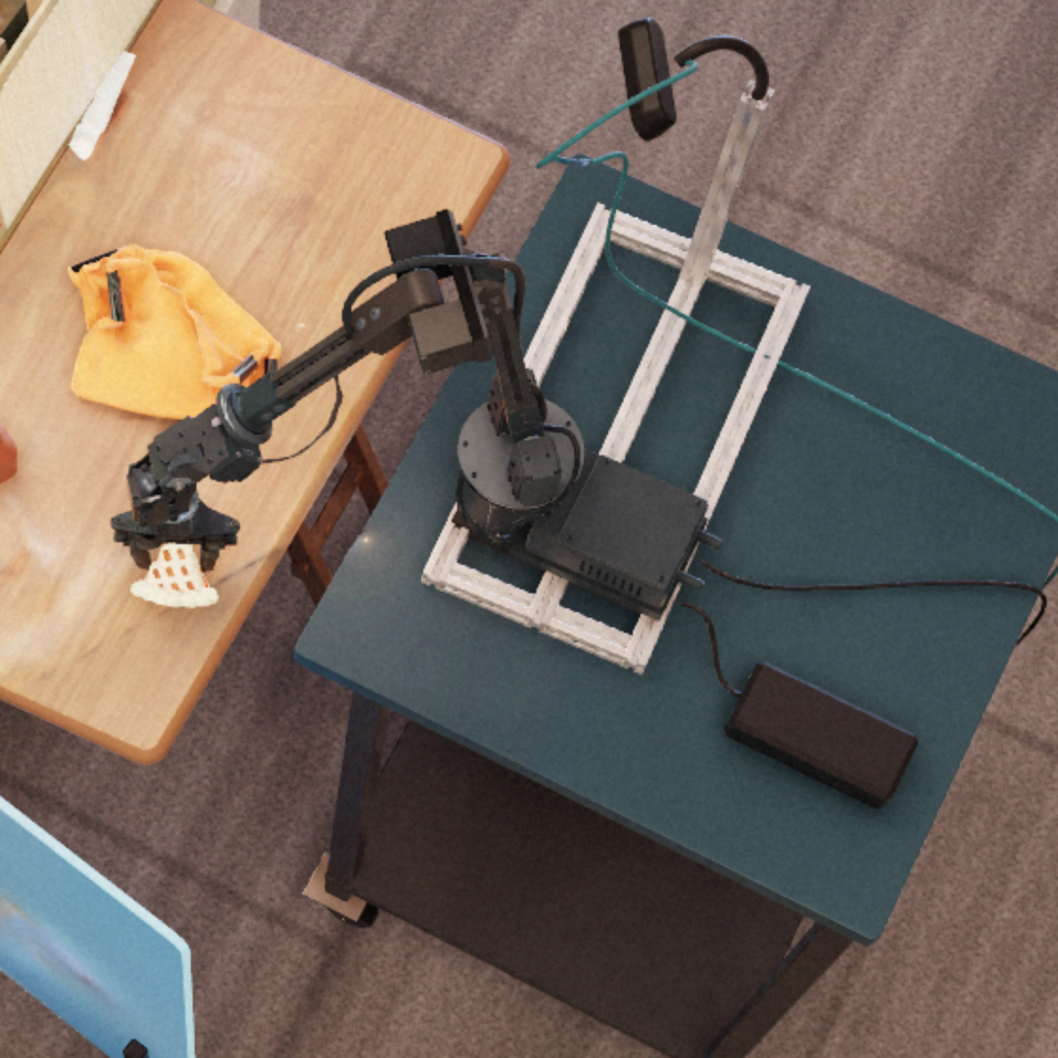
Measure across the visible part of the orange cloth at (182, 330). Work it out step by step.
Real size ≈ 15.1 cm
Edges: (86, 332), (265, 329)
Size in the image = √((265 - 86)² + (332 - 329)²) = 179 px
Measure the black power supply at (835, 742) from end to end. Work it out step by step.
Real size ≈ 13.9 cm
Edges: (740, 695), (902, 775)
Size in the image = √((902 - 740)² + (775 - 695)²) = 181 px
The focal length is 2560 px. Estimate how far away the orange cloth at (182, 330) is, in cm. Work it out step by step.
Depth = focal length · real size / size in the image = 2560 · 15.1 / 179 = 216.0 cm
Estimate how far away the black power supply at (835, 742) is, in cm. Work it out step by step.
Depth = focal length · real size / size in the image = 2560 · 13.9 / 181 = 196.6 cm
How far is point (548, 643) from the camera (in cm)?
207.9
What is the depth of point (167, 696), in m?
2.063
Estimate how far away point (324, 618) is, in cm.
208.6
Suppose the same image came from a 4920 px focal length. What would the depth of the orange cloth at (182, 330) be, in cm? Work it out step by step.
Depth = focal length · real size / size in the image = 4920 · 15.1 / 179 = 415.0 cm
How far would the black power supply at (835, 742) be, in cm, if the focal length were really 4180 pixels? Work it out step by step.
Depth = focal length · real size / size in the image = 4180 · 13.9 / 181 = 321.0 cm
